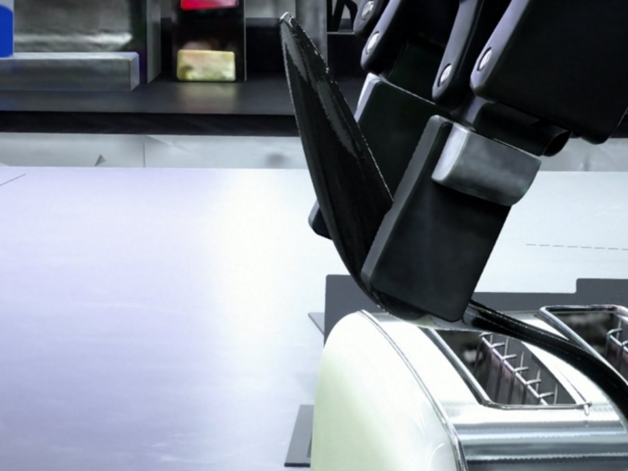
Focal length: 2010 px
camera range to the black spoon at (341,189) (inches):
16.3
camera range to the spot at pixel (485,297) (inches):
50.7
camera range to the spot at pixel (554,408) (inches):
25.6
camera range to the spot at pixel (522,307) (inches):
50.5
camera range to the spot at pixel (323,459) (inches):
30.6
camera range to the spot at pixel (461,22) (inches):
15.6
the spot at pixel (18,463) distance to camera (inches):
45.8
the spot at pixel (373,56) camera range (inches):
17.8
